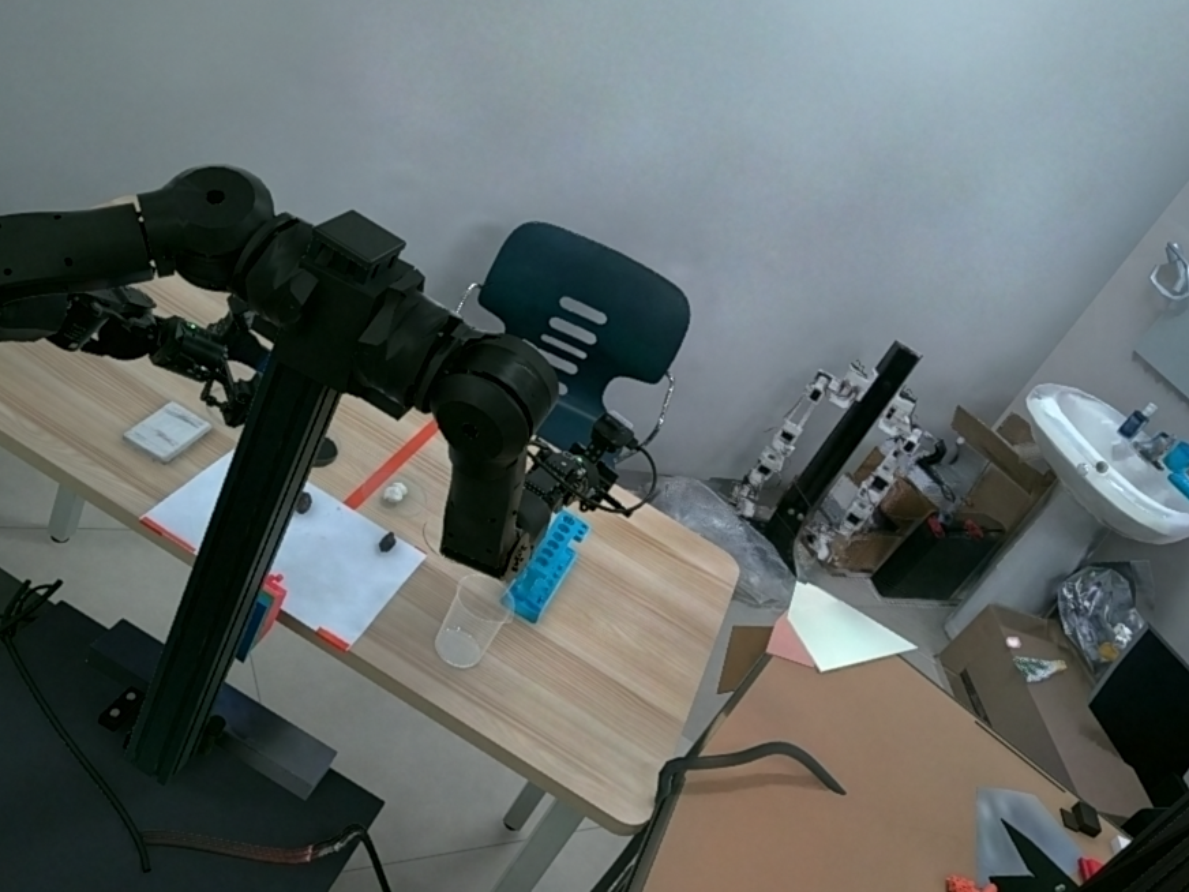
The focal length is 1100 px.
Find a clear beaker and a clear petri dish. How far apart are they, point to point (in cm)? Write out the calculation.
Clear beaker: pixel (469, 619), depth ≈ 132.2 cm
Clear petri dish: pixel (372, 493), depth ≈ 154.2 cm
Difference across the image ≈ 21.2 cm
Depth difference = 154.2 - 132.2 = 22.0 cm
Distance = √(difference across the image² + depth difference²) = √(21.2² + 22.0²) = 30.6 cm
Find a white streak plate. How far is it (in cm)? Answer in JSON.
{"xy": [186, 430], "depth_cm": 146.3}
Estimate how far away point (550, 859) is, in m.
1.407
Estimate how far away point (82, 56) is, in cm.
195.5
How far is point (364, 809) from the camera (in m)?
1.400
